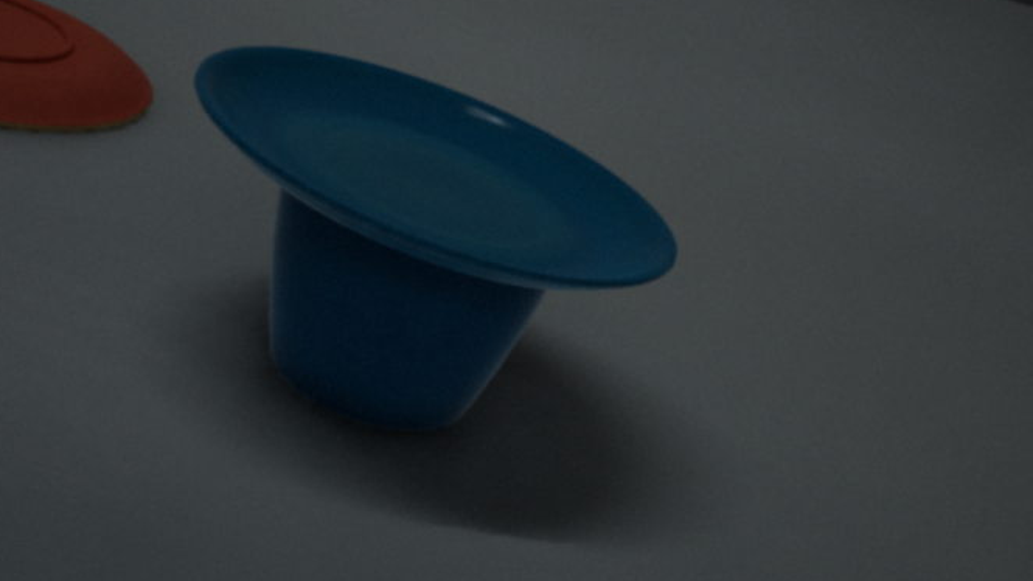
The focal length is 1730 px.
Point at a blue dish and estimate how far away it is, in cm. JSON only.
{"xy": [513, 174], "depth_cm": 36.2}
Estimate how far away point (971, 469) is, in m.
0.413
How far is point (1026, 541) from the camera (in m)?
0.386
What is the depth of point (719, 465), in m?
0.372
